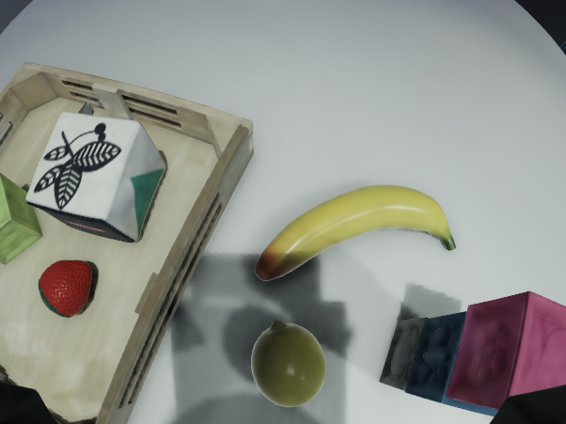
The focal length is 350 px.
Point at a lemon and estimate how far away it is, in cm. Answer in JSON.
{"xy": [298, 368], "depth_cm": 22.1}
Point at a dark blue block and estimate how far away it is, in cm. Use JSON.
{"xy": [439, 350], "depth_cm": 19.5}
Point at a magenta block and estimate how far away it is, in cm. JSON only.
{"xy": [514, 353], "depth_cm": 12.7}
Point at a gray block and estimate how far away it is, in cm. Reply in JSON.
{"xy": [404, 339], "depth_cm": 25.3}
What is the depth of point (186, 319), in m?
0.28
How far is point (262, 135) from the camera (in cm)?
31.4
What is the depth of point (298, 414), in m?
0.26
